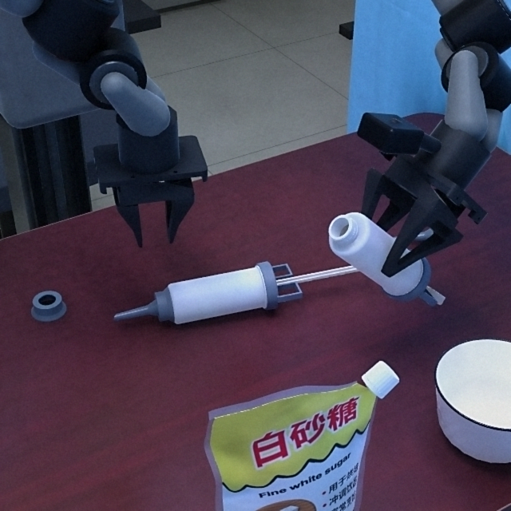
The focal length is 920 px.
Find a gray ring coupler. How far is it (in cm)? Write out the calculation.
Pixel: (44, 311)
Edge pixels: (33, 306), (66, 306)
Apparent size = 66 − 33 = 33 px
Actual size ≈ 3.6 cm
Depth = focal length × actual size / apparent size = 920 × 3.6 / 33 = 100.4 cm
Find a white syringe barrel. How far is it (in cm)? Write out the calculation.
Pixel: (361, 242)
Edge pixels: (360, 271), (388, 234)
Apparent size = √((388 − 360)² + (271 − 234)²) = 46 px
Actual size ≈ 4.3 cm
Depth = focal length × actual size / apparent size = 920 × 4.3 / 46 = 86.0 cm
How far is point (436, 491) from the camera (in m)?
0.81
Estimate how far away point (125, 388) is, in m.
0.91
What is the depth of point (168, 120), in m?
0.83
